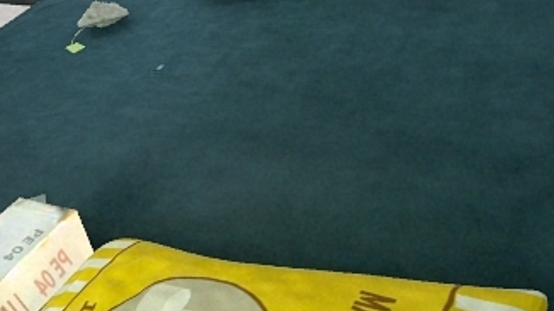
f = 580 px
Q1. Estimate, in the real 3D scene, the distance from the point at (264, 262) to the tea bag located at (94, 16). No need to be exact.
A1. 40 cm

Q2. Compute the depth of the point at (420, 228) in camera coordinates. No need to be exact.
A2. 36 cm

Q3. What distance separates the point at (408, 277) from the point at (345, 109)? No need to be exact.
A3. 17 cm

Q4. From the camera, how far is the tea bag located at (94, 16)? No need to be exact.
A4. 63 cm

